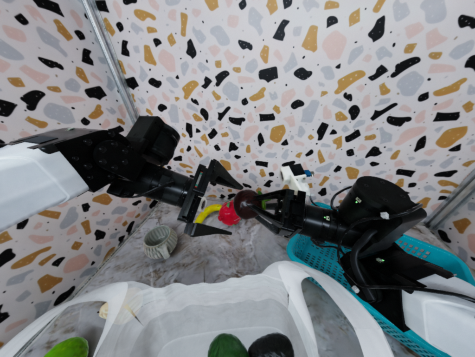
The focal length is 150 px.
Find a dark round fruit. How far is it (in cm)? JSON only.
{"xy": [240, 200], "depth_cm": 27.7}
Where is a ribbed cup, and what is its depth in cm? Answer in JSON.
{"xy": [159, 248], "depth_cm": 46.3}
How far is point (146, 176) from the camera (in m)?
0.227
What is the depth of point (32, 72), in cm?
36.1
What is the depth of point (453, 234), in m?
0.524
